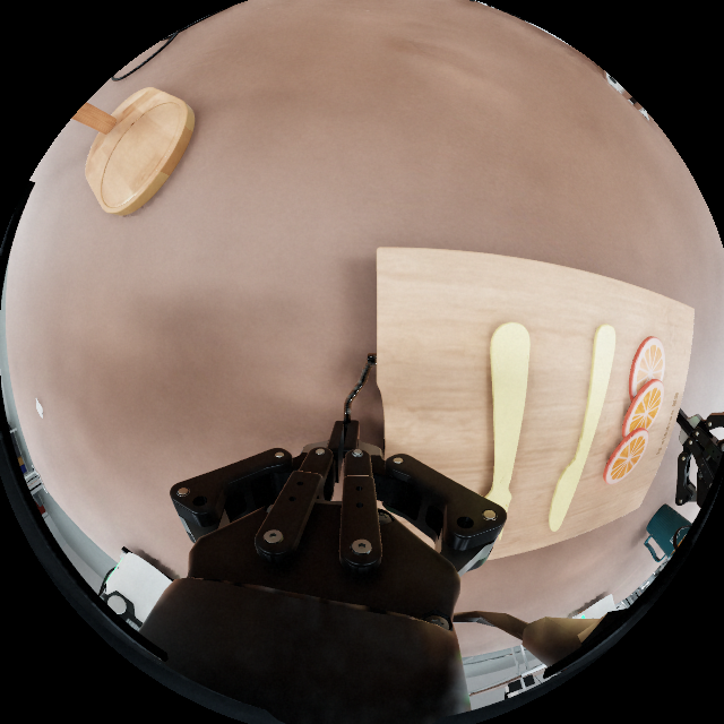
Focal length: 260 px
The offset in depth of pixel (162, 403) relative to pixel (569, 276) is 7 cm.
As far as I can tell, the yellow knife at (562, 490) is 14 cm from the camera.
Looking at the orange slice at (643, 411) and pixel (468, 604), what sits nearer the lens is the orange slice at (643, 411).
Between pixel (178, 284) and pixel (355, 121), the one more in the foreground is pixel (355, 121).
